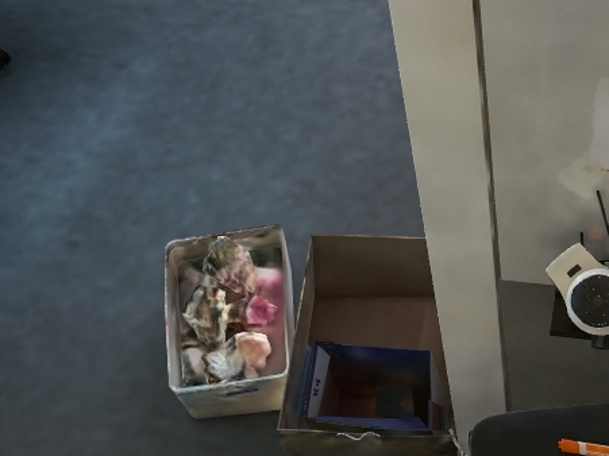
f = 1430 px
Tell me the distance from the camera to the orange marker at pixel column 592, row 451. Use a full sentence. The distance between the camera and the orange marker at pixel column 592, row 451 comes out to 219cm.
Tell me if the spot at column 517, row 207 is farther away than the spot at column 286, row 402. No.
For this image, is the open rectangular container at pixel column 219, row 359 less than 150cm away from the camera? No.
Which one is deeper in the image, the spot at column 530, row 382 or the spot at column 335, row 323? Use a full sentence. From the camera's viewpoint, the farther of the spot at column 335, row 323 and the spot at column 530, row 382 is the spot at column 335, row 323.
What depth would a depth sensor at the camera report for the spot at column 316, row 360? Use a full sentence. The camera sees the spot at column 316, row 360 at a depth of 291cm.
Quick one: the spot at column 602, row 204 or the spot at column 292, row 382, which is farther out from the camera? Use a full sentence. Measured from the camera, the farther of the spot at column 292, row 382 and the spot at column 602, row 204 is the spot at column 292, row 382.
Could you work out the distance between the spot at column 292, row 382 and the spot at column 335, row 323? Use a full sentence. The distance separating the spot at column 292, row 382 and the spot at column 335, row 323 is roughly 31cm.
